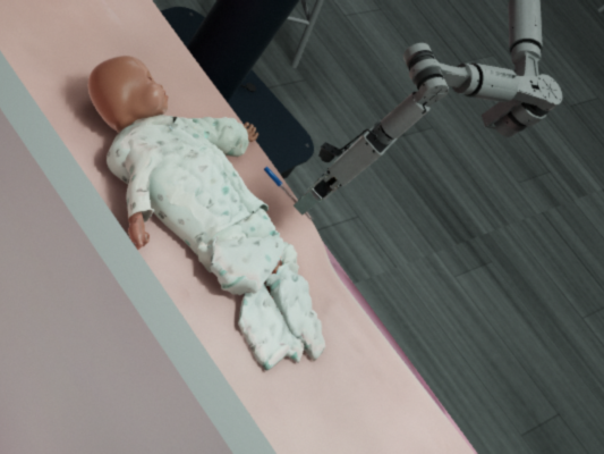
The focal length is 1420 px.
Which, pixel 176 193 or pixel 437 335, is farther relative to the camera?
pixel 437 335

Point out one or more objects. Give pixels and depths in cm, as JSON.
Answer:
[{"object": "baby doll", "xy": [230, 229], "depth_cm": 238.5}]

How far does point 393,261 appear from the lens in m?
3.842

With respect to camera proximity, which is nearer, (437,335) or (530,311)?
(437,335)

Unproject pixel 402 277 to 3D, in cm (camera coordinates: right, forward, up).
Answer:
(27.1, 382.1, -13.5)

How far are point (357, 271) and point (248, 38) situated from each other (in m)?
0.833

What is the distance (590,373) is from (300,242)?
170.0 centimetres

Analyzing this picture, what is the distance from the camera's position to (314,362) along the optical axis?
2.364 m

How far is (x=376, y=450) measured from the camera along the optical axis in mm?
2313

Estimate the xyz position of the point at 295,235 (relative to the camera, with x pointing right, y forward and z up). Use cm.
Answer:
(-1.2, 253.6, -1.5)

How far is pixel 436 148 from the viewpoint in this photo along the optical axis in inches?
168.31

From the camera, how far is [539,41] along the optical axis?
2594 millimetres

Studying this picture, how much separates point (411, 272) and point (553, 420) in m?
0.541

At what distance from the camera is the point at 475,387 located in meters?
3.695

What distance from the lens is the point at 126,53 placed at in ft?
8.558

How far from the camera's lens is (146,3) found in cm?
273.2

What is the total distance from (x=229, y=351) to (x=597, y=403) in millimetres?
1898
